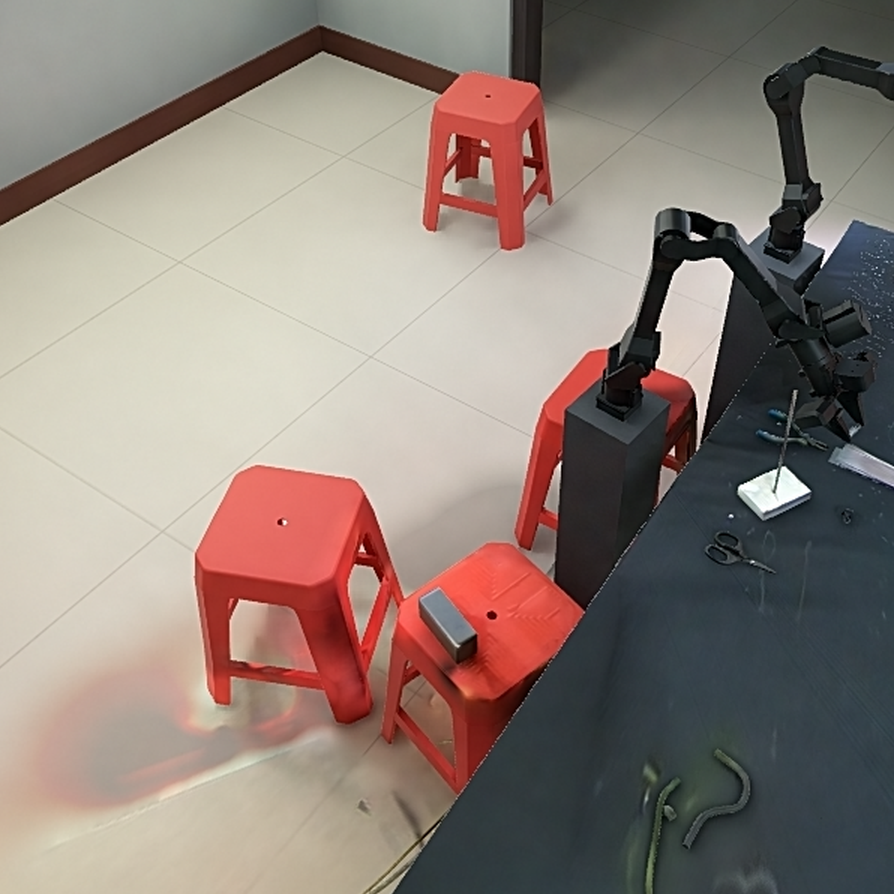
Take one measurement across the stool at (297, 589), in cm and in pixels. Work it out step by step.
Actual size ≈ 44.2 cm
Opposite edges: (283, 683), (315, 474)
Size in the image = √((315 - 283)² + (683 - 474)²) = 211 px
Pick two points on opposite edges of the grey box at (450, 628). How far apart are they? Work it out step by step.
Actual size ≈ 14.0 cm
Opposite edges: (423, 594), (471, 655)
Size in the image = √((471 - 423)² + (655 - 594)²) = 78 px
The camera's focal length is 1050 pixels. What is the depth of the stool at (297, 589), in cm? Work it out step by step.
Distance = focal length · actual size / size in the image = 1050 · 44.2 / 211 = 220.0 cm
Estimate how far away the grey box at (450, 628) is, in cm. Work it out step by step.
Distance = focal length · actual size / size in the image = 1050 · 14.0 / 78 = 188.5 cm
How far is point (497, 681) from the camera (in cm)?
184.3
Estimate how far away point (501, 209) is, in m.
3.402
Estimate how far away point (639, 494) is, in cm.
202.4
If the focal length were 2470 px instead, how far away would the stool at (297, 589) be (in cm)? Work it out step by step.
Distance = focal length · actual size / size in the image = 2470 · 44.2 / 211 = 517.4 cm
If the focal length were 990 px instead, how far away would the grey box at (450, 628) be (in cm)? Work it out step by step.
Distance = focal length · actual size / size in the image = 990 · 14.0 / 78 = 177.7 cm
